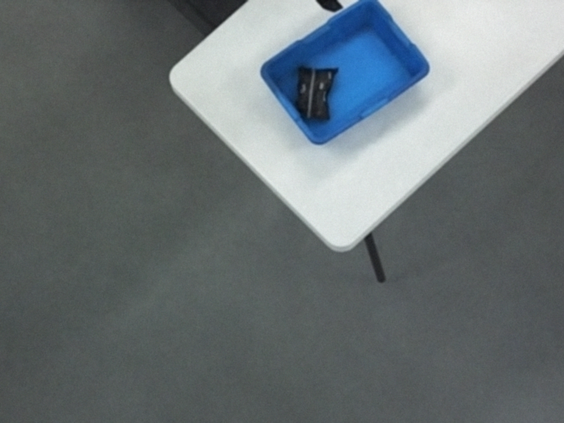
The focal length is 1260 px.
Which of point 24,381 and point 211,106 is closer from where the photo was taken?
point 211,106

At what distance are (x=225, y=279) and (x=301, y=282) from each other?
213mm

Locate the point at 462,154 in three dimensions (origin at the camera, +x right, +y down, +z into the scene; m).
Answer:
(0.517, -0.163, 3.609)

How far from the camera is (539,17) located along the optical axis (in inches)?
113.78

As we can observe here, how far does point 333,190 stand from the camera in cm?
278.3

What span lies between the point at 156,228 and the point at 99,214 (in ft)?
0.563

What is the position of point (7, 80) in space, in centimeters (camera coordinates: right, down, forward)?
(-82.7, -39.5, 378.7)

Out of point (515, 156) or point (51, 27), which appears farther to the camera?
point (51, 27)

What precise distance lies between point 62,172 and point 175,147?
341mm

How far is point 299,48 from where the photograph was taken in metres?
2.834

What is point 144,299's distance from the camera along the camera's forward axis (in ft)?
11.590

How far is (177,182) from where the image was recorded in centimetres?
364.1

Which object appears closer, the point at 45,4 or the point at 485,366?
the point at 485,366

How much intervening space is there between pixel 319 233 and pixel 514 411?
94.5 cm

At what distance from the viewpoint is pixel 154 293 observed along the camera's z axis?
3.536m

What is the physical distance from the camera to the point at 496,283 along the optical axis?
3478 millimetres

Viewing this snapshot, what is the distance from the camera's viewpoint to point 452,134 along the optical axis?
2809mm
